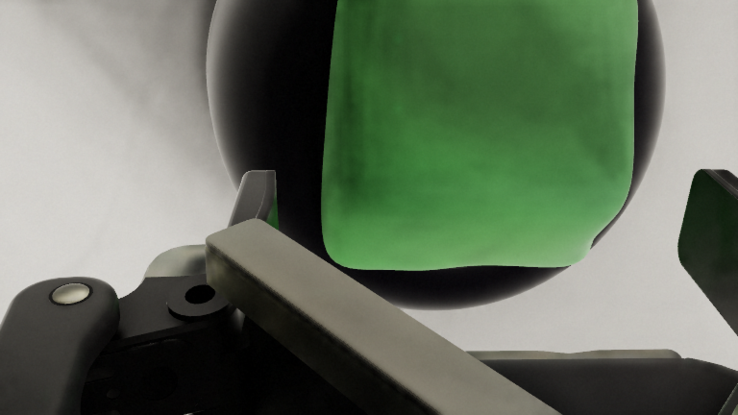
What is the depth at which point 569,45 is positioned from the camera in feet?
0.637

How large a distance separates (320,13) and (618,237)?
177 millimetres

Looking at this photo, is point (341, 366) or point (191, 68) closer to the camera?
point (341, 366)

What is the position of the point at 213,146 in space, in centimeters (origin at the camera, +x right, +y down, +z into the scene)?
(-6.1, -2.4, 30.7)

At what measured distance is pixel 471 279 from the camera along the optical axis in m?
0.259

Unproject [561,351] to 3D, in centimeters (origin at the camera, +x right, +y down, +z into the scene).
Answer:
(8.9, 6.6, 35.8)

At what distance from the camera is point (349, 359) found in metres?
0.086

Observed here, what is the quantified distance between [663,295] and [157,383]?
285mm

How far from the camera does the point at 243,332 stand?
0.394ft

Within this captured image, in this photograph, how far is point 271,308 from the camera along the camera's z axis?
0.318 feet

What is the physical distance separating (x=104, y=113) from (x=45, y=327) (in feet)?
0.703

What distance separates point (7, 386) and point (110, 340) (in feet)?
0.064

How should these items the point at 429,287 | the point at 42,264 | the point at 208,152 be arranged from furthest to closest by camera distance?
1. the point at 42,264
2. the point at 208,152
3. the point at 429,287

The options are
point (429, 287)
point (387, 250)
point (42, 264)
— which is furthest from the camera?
point (42, 264)

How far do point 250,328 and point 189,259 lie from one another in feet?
0.063

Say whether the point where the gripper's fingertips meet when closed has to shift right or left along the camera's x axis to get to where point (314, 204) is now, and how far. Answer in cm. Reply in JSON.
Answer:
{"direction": "left", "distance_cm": 4.1}

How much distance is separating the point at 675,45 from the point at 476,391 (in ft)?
0.832

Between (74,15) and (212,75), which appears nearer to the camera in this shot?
(212,75)

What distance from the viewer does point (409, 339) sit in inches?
3.43

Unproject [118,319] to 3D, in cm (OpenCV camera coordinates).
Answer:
(-3.5, 1.6, 10.9)

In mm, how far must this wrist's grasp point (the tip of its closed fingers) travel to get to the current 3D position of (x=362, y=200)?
30

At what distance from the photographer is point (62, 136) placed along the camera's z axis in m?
0.303

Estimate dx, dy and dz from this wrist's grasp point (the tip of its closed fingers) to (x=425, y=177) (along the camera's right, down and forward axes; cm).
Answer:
(-1.1, -0.2, 1.0)

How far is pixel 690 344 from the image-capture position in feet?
1.179

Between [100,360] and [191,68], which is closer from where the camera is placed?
[100,360]

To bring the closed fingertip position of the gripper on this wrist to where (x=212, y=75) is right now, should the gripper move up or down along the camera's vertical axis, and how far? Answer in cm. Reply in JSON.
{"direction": "up", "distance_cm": 3.9}

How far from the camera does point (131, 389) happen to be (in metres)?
0.111
